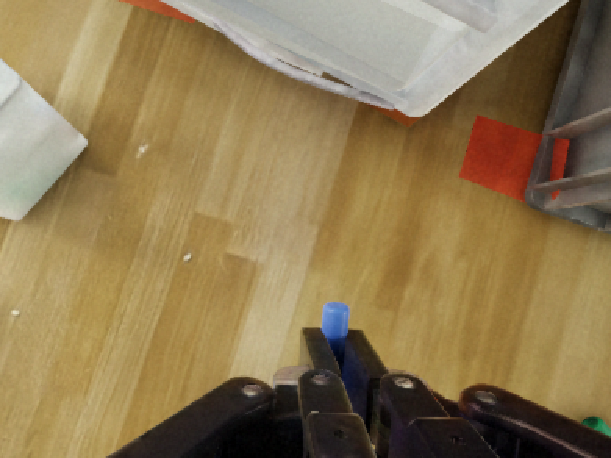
Between point (446, 207) and point (71, 213), the greater distance from the camera belongs to point (446, 207).
Point (608, 144) lies at roughly 28 cm from the camera.
The 3D distance between point (49, 275) and point (149, 233) comes to 7 cm.
